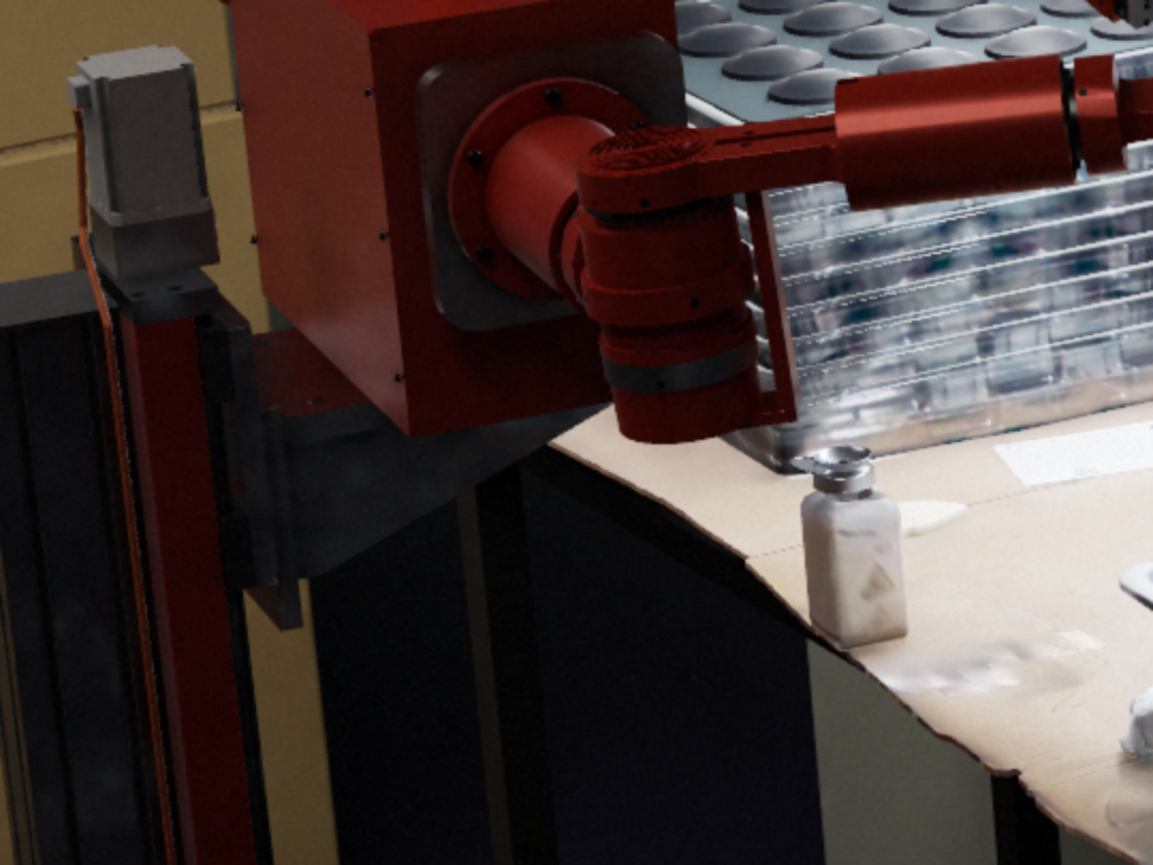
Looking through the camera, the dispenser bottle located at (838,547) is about 3.95 metres away.
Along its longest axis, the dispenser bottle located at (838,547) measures 0.12 metres.
